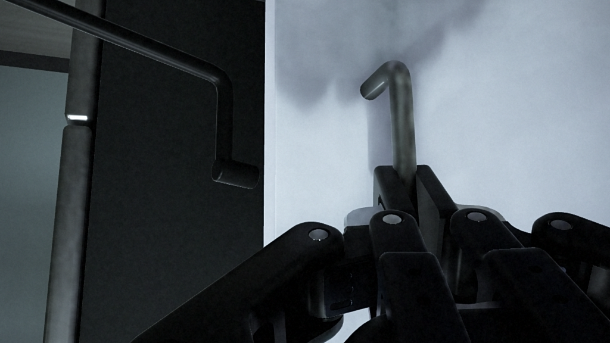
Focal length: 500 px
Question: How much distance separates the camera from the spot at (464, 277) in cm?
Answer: Approximately 12.6 cm

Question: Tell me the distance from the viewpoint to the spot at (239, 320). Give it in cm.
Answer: Approximately 9.1 cm

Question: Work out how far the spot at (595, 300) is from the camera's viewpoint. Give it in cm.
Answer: Approximately 12.1 cm

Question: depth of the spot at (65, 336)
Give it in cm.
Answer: Approximately 88.3 cm

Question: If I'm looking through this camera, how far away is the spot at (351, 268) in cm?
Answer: Approximately 11.8 cm

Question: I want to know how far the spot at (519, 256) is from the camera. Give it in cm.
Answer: Approximately 9.9 cm

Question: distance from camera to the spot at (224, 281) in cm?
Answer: Approximately 10.2 cm

